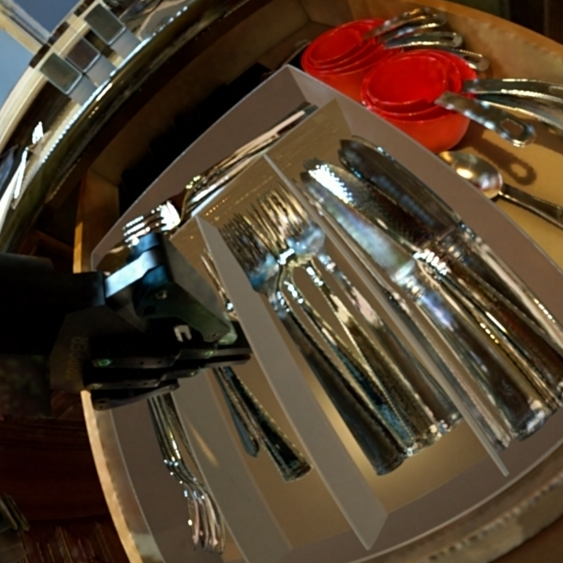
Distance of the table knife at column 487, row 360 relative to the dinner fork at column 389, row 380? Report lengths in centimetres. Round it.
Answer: 6
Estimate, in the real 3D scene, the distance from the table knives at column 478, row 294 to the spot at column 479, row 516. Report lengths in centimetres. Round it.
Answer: 11
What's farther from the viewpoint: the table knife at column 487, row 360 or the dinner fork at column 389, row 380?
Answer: dinner fork
